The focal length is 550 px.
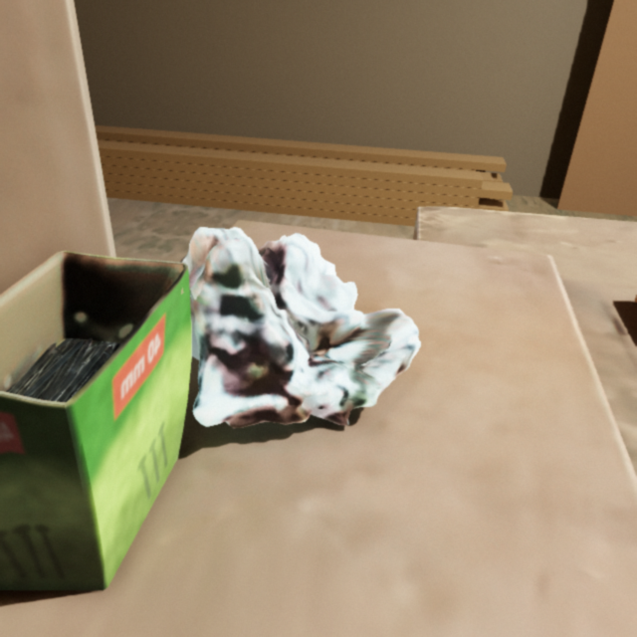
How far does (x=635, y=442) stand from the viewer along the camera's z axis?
252 millimetres

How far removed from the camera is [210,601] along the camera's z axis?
0.554ft

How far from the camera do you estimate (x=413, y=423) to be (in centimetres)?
24.1

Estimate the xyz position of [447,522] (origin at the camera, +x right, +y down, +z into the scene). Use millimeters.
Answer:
(46, 72, 197)

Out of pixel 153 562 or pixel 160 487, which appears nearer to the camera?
pixel 153 562

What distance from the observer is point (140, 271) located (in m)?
0.197

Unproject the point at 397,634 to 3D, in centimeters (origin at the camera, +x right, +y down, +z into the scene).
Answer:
(2.3, 9.3, 16.2)

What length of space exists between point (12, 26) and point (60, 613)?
7.27 inches

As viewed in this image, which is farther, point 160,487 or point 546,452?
point 546,452

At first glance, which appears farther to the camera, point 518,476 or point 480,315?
point 480,315

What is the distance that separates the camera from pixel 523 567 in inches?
7.20

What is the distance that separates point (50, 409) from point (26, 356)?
2.53 inches

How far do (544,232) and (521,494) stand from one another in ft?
1.032

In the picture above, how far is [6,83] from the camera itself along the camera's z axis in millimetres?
181

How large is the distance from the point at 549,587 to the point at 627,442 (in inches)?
4.11

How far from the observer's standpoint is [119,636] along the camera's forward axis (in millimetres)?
159

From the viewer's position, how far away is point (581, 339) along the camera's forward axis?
11.98 inches
